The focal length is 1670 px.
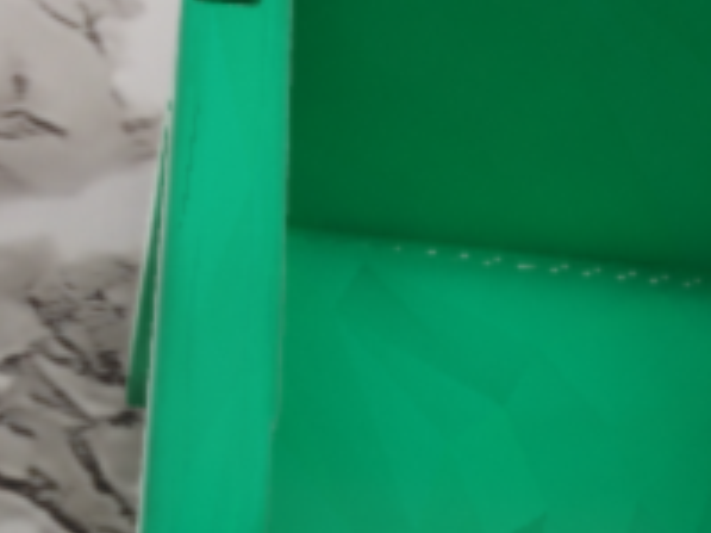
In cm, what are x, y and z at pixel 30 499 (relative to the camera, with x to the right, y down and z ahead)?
(-4.2, 3.0, 21.5)

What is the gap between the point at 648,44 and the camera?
20.6 cm

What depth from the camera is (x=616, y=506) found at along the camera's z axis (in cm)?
22.9

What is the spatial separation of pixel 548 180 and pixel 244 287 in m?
0.10

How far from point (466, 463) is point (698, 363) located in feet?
0.13

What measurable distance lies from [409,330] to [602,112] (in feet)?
0.14

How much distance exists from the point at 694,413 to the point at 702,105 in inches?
1.87

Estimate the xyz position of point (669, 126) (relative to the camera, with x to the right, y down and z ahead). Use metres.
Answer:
(0.041, -0.018, 0.221)

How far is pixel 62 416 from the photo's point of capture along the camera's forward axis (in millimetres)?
222

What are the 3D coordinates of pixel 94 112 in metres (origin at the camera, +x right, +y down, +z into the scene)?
(-0.039, -0.023, 0.250)

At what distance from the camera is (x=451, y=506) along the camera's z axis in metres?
0.22

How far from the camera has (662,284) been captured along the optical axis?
9.88 inches

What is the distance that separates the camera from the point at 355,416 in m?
0.23

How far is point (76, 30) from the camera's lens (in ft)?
0.84

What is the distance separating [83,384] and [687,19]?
0.302 ft

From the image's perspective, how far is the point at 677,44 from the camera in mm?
206

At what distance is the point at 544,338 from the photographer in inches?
9.50
